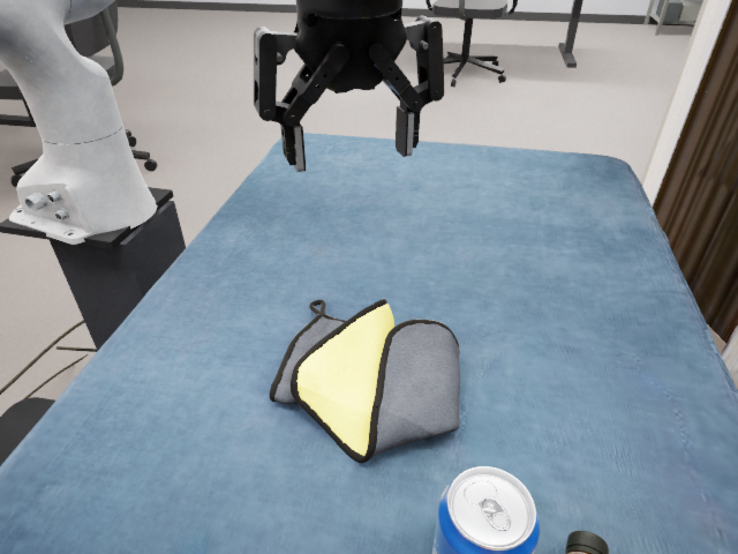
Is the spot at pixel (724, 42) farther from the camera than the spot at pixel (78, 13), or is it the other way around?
the spot at pixel (724, 42)

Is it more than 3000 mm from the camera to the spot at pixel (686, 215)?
no

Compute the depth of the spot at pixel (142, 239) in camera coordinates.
approx. 832 mm

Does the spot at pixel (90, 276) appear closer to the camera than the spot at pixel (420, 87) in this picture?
no

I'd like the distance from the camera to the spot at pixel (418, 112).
approx. 428 mm

